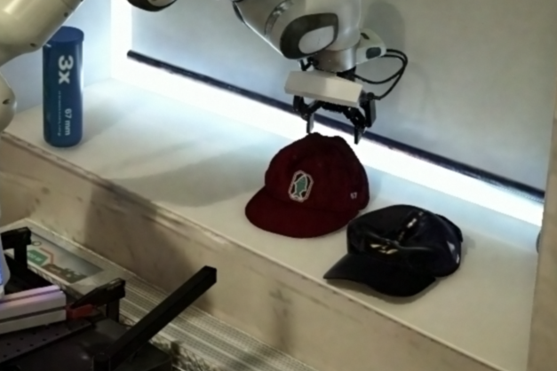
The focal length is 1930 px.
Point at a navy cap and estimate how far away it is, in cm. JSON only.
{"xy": [387, 242], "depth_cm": 318.9}
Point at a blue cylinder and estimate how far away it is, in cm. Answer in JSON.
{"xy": [68, 79], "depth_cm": 350.4}
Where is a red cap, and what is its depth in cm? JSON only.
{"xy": [303, 171], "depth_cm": 337.1}
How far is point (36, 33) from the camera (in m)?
2.88
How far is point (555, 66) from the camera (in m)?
3.27
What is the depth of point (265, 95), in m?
3.68
